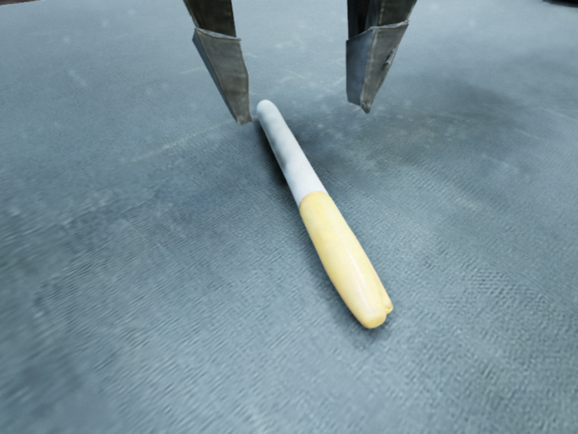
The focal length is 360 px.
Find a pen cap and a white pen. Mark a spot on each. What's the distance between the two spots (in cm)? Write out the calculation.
Pen cap: at (344, 255), depth ≈ 10.9 cm
White pen: at (306, 184), depth ≈ 13.5 cm
Offset in the image plane ≈ 2.6 cm
Depth offset = 13.5 − 10.9 = 2.6 cm
Distance = √(offset in the image plane² + depth offset²) = √(2.6² + 2.6²) = 3.7 cm
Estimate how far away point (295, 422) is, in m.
0.09
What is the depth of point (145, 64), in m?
0.25
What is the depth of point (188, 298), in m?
0.11
